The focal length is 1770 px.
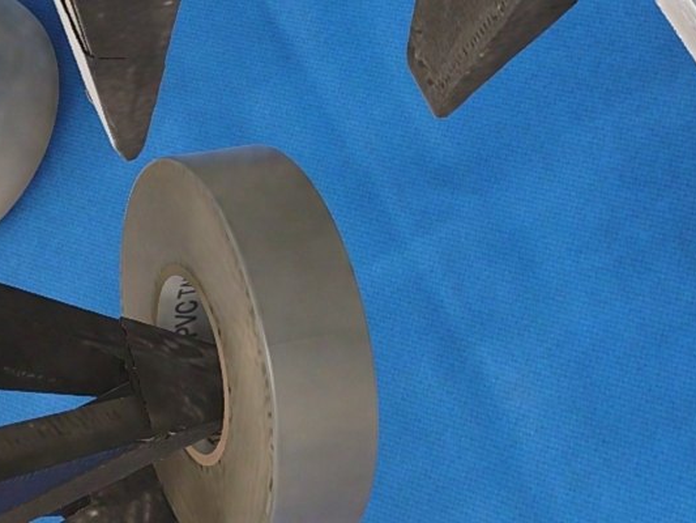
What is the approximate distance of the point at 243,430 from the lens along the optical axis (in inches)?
11.65

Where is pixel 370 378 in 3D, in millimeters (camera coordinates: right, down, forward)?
(4, 19, 289)

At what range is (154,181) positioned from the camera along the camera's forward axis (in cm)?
31.7

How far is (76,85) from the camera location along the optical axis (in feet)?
1.977

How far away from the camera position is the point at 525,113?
52.0 centimetres

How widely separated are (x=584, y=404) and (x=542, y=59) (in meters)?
0.109

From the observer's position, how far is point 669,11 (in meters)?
0.421

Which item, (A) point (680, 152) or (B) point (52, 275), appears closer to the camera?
(A) point (680, 152)

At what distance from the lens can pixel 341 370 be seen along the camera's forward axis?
0.287 m

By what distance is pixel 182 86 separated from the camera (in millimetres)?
582

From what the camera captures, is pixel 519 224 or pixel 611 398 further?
pixel 519 224

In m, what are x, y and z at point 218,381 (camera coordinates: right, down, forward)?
(-0.023, 0.022, 0.321)

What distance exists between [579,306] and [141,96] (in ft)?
0.868

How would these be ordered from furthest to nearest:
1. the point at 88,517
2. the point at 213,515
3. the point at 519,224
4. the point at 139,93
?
1. the point at 519,224
2. the point at 88,517
3. the point at 213,515
4. the point at 139,93

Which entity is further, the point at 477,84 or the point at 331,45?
the point at 331,45

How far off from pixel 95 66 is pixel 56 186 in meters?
0.363

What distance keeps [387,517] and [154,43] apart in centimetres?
27.9

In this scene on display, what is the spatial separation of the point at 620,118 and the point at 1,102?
203 millimetres

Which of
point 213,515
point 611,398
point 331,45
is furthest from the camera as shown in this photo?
point 331,45

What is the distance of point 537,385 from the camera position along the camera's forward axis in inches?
19.17

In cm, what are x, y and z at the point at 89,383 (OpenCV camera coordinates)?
(-4.6, 2.2, 31.3)

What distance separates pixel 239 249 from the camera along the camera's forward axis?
28.6 cm

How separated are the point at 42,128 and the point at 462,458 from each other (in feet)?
0.647
